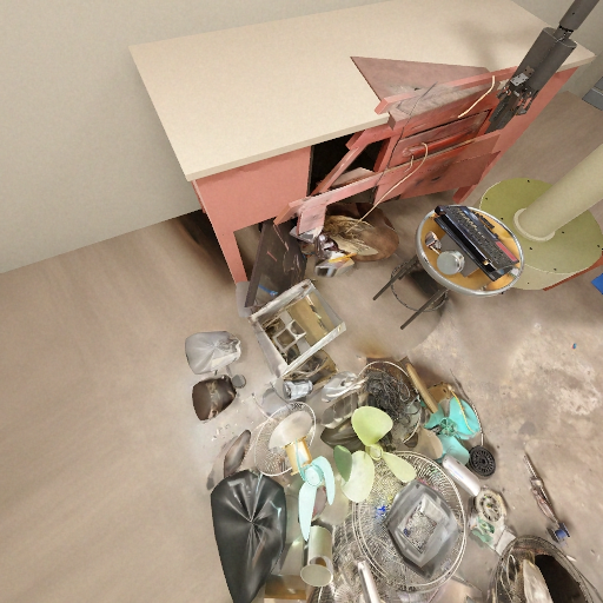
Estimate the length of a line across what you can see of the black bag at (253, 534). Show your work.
Physical size ≈ 25.3 cm
Opposite edges: (215, 539), (286, 531)
Size in the image = √((286 − 215)² + (539 − 531)²) = 71 px
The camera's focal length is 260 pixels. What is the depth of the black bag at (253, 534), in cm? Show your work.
Distance = focal length × physical size ÷ size in the image = 260 × 25.3 ÷ 71 = 92.6 cm
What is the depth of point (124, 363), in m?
1.234
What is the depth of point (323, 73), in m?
0.881
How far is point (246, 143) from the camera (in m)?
0.729
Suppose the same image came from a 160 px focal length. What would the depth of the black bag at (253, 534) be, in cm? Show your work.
Distance = focal length × physical size ÷ size in the image = 160 × 25.3 ÷ 71 = 57.0 cm
